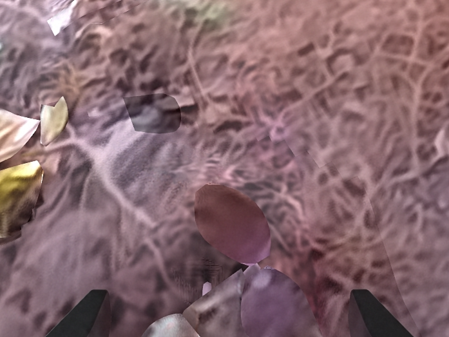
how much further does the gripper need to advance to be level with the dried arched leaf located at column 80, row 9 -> 0.162 m
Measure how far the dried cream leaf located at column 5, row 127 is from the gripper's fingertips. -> 0.150 m
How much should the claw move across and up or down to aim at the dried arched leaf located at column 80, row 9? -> 0.077 m left and 0.039 m up
